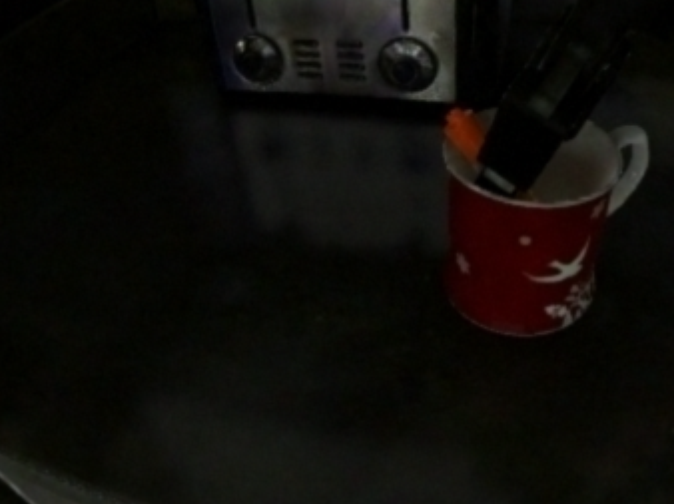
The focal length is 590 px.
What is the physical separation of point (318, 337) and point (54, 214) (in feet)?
0.87

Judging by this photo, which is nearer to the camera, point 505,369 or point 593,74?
point 593,74

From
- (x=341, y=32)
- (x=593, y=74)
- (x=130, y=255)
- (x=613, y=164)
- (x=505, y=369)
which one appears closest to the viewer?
(x=593, y=74)

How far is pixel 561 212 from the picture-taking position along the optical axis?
0.817 ft

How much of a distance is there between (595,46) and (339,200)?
25.0 centimetres

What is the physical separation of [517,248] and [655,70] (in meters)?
0.40

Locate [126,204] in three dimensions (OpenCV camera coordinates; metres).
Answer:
(-0.167, -0.035, 0.444)

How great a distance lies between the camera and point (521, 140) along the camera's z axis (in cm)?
20.5

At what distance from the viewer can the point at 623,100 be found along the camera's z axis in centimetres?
48.2

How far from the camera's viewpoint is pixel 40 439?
29.0 cm

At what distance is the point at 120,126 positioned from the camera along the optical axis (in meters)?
0.54

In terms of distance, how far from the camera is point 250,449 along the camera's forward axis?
0.28m

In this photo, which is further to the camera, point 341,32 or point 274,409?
point 341,32

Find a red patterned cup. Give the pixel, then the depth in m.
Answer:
(555, 242), 0.263 m

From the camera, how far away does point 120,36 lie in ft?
2.29

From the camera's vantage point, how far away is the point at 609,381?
10.90 inches

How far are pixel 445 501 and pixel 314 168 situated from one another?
27.9 centimetres

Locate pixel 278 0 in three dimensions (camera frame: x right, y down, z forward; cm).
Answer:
(-5.3, -21.1, 46.3)
